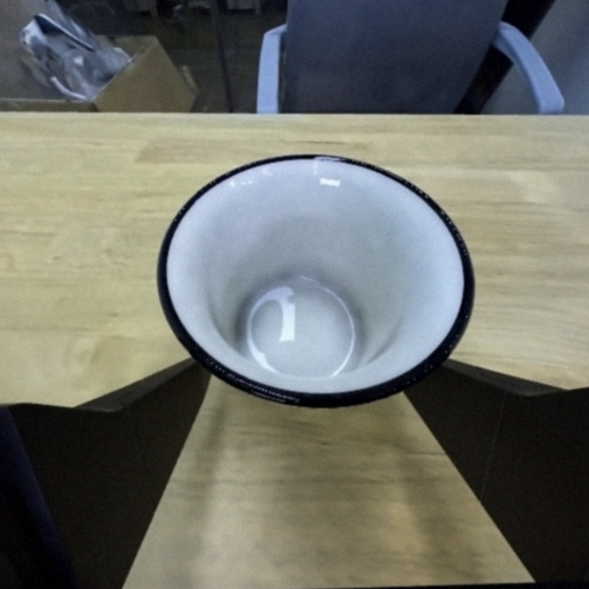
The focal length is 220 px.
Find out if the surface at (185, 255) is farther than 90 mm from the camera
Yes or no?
No
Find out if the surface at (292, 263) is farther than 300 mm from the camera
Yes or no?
No
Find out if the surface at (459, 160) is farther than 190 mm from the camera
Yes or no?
Yes
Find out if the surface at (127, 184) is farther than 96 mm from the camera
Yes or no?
Yes
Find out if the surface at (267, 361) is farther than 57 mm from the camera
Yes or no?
Yes
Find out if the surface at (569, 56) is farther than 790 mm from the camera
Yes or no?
Yes
